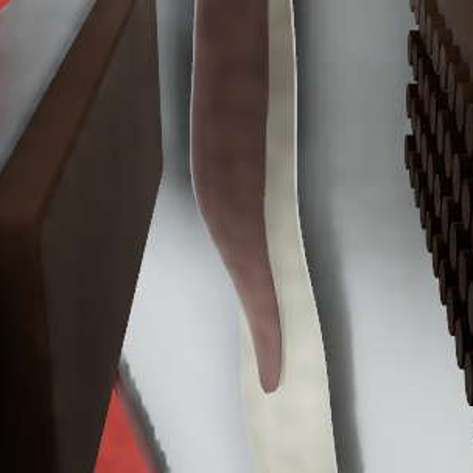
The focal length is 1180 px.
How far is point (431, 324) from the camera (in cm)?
13.7
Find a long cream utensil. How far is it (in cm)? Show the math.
Location: (263, 209)
Opposite edges: (191, 104), (296, 98)
Size in pixels = √((296 − 191)² + (104 − 98)²) = 105 px
True size ≈ 1.1 cm
Depth = focal length × true size ÷ size in pixels = 1180 × 1.1 ÷ 105 = 12.4 cm
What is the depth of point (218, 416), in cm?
14.2
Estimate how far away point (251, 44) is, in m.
0.114
